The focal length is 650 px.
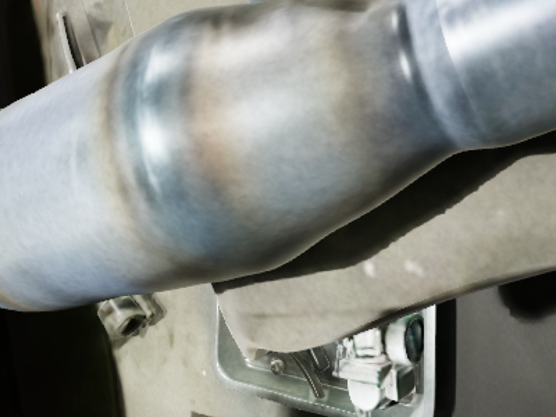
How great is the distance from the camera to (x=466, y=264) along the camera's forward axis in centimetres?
23.1

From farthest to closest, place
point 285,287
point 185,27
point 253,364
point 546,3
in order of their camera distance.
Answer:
point 253,364 → point 285,287 → point 185,27 → point 546,3

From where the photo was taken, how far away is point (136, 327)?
2.558 feet

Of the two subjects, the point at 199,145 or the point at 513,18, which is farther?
the point at 199,145

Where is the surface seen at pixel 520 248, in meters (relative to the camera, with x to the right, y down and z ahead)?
(0.083, 0.013, 0.219)

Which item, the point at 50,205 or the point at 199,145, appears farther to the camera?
the point at 50,205

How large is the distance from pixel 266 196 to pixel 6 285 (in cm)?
12.8

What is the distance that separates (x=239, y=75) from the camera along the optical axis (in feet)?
0.62

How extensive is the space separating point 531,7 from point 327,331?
0.16m

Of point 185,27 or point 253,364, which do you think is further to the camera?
point 253,364

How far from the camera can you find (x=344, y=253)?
0.25 m

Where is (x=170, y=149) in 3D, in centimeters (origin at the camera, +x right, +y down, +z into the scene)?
(-3.2, -1.8, 19.3)

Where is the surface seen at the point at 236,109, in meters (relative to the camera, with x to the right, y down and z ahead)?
(-0.012, -0.029, 0.189)

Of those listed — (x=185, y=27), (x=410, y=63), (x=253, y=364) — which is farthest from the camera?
(x=253, y=364)

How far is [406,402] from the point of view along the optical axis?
57.0 cm

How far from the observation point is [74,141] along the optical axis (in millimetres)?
214

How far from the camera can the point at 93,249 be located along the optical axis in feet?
0.74

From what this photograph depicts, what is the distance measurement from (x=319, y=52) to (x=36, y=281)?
0.476 ft

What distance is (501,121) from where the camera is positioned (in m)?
0.17

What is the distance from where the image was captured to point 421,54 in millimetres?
171

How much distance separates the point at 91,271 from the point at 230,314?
0.319ft

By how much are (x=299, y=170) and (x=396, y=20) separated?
0.05 meters
